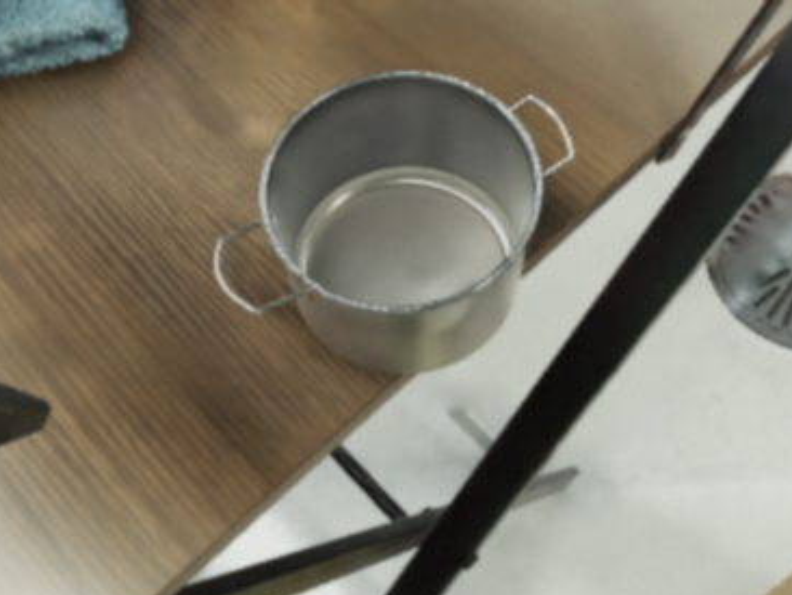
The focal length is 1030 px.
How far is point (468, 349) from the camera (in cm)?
38.2
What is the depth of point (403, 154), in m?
0.412
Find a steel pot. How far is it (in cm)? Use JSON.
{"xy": [342, 197], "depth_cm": 42.3}
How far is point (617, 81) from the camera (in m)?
0.435
